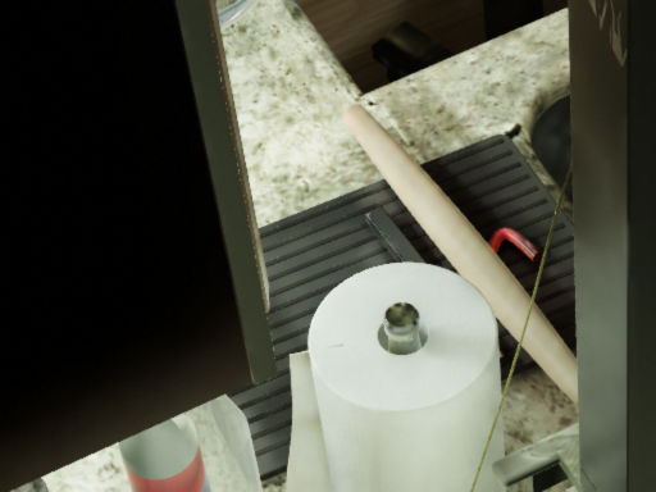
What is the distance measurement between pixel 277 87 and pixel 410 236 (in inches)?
10.83

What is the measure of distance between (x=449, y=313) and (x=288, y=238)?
468 mm

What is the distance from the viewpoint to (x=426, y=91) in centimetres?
247.4

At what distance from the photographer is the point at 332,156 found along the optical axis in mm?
2426

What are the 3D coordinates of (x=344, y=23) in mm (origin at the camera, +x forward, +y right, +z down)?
(3849, 27, -376)

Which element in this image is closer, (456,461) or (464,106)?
(456,461)

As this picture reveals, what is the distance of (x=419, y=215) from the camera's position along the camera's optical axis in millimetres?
2308

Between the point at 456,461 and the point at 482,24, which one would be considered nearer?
the point at 456,461

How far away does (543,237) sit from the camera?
91.01 inches

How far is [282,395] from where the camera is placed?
2.218 metres

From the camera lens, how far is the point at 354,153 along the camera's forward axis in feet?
7.961

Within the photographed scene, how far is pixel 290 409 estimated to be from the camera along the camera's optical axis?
2.206 metres

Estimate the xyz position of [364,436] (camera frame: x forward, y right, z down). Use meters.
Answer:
(1.881, 0.030, 0.157)

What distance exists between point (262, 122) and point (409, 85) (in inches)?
6.54

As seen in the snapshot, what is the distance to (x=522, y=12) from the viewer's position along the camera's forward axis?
129.28 inches

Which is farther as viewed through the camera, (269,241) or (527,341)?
(269,241)
